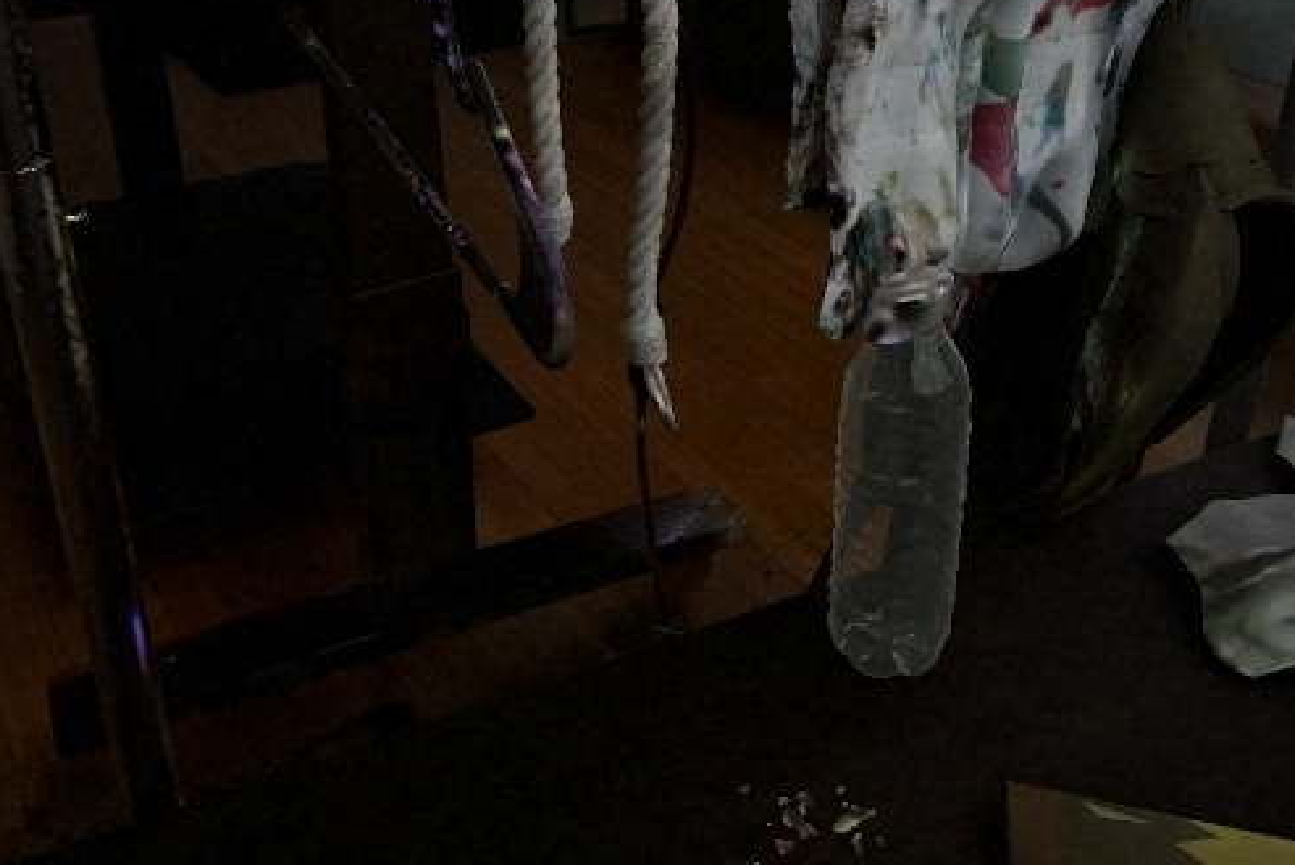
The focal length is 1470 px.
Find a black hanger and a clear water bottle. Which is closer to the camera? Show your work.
Black hanger: at (539, 293), depth ≈ 48.6 cm
Clear water bottle: at (915, 429), depth ≈ 64.0 cm
Depths: 48.6 < 64.0
Answer: black hanger
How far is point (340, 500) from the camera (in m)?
1.678
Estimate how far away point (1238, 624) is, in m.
0.719
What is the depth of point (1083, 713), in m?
0.693
